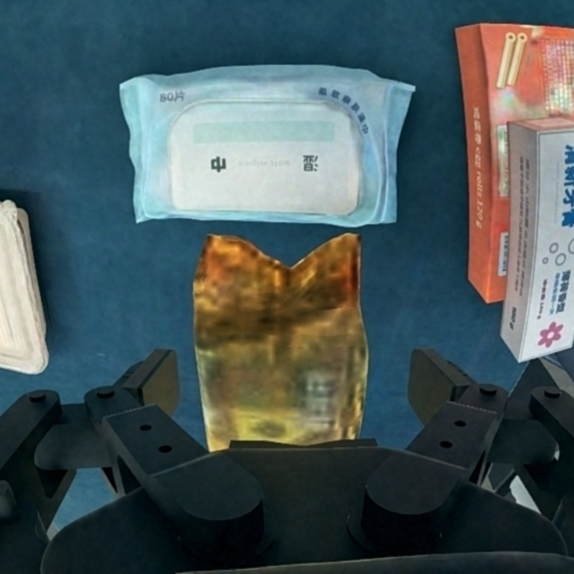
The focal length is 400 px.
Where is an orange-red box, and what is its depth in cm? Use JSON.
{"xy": [524, 72], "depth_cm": 21.3}
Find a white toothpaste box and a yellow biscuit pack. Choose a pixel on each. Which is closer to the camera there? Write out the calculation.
White toothpaste box: at (537, 315), depth: about 26.8 cm
Yellow biscuit pack: at (286, 356), depth: about 11.7 cm
Comparison: 11.7 < 26.8
Answer: yellow biscuit pack
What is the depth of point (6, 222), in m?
0.267
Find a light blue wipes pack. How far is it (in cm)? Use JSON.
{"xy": [318, 138], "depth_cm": 21.5}
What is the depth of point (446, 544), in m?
0.046
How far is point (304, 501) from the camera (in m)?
0.059
